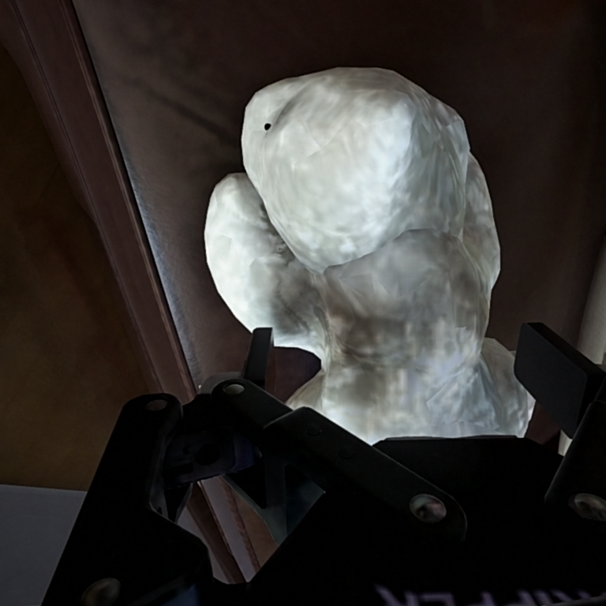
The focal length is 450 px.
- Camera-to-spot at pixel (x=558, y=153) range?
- 261 millimetres
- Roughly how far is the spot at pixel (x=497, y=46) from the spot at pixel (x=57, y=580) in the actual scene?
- 260 millimetres
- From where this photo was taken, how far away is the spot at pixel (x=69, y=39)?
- 167 millimetres
